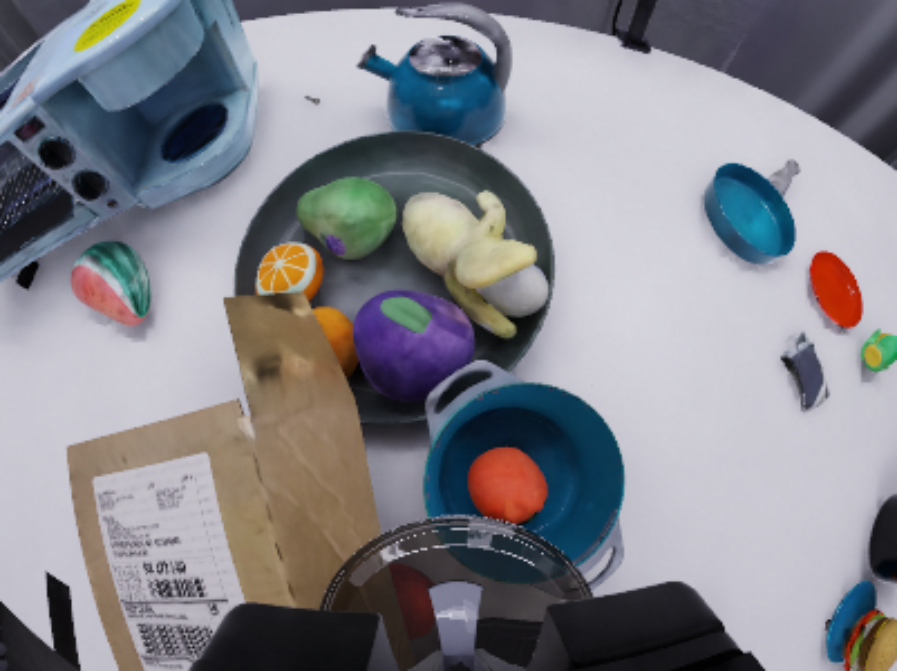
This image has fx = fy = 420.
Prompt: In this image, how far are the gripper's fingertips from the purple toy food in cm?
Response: 16.9 centimeters, roughly.

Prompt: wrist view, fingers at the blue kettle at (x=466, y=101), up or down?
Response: Move the hand up.

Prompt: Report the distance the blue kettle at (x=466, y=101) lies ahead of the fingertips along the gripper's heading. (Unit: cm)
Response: I'd say 24.1 centimeters.

